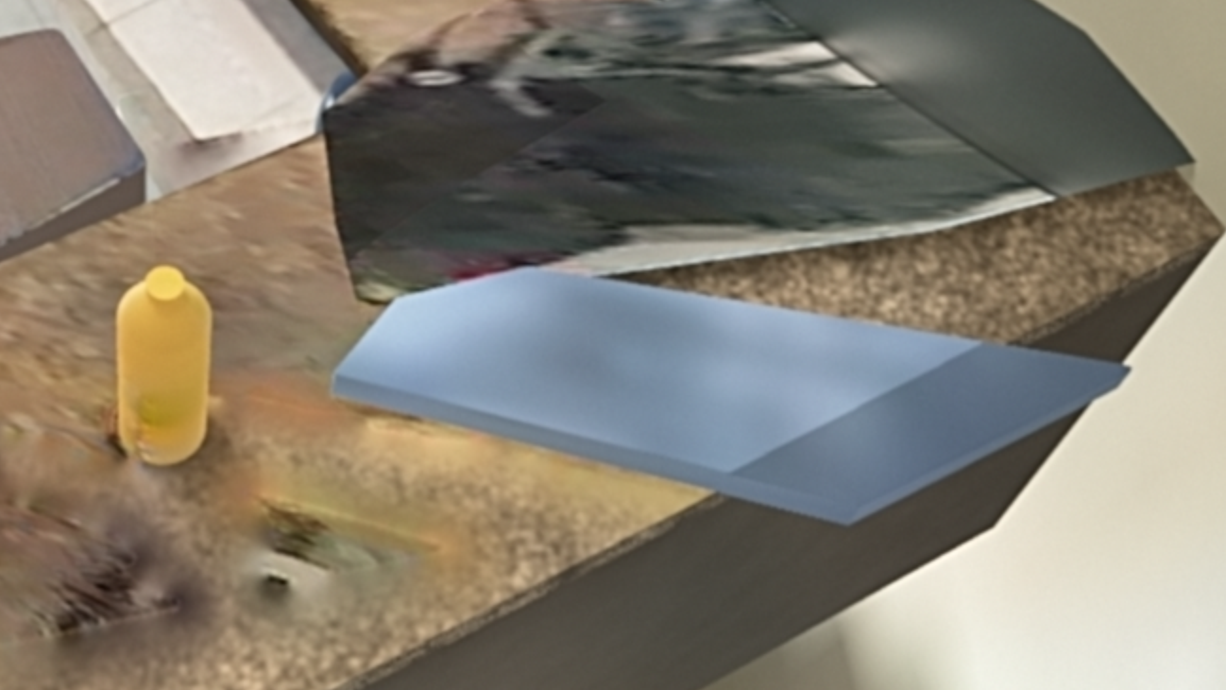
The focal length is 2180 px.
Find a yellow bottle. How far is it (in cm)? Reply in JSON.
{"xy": [174, 329], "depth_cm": 217.6}
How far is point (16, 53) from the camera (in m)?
3.056
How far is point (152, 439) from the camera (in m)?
2.339
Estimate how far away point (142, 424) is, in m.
2.316
